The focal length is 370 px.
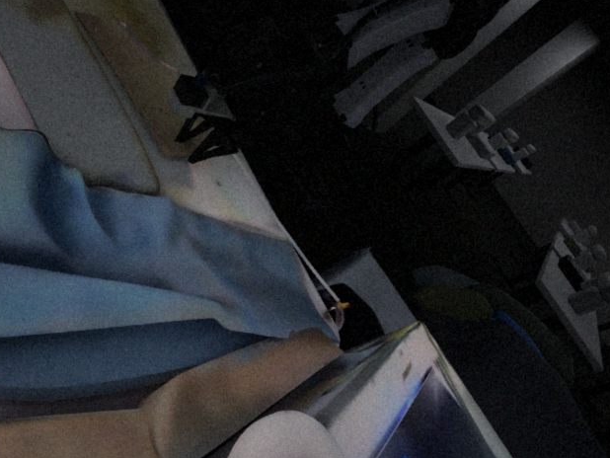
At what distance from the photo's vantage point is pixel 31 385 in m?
0.28

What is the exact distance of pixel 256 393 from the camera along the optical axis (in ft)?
1.16

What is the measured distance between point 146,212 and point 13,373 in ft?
0.76

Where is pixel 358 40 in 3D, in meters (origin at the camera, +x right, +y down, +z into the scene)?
(0.076, -0.266, 0.520)

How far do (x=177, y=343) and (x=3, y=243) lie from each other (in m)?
0.18

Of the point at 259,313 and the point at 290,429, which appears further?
the point at 259,313

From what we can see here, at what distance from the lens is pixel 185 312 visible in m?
0.34

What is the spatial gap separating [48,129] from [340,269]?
2.245 feet

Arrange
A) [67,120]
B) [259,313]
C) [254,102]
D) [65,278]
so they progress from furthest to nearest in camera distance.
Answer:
[254,102], [67,120], [259,313], [65,278]

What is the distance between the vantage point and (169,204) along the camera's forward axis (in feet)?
1.63

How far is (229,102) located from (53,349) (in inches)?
15.30

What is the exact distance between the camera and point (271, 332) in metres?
0.42

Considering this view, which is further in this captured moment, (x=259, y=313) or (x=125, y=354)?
(x=259, y=313)

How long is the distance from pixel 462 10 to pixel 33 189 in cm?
60.0

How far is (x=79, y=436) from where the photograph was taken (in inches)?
10.37

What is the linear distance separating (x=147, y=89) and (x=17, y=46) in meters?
0.17

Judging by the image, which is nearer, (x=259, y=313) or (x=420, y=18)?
(x=259, y=313)

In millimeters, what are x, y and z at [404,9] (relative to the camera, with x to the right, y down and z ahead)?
(143, -317, 530)

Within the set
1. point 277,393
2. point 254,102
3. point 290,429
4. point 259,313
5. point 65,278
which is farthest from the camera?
point 254,102

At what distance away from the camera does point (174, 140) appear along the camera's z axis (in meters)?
0.59

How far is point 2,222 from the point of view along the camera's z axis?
330mm

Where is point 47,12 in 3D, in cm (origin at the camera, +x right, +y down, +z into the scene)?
(-37.5, -31.6, 53.7)

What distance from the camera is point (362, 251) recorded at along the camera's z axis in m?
1.07
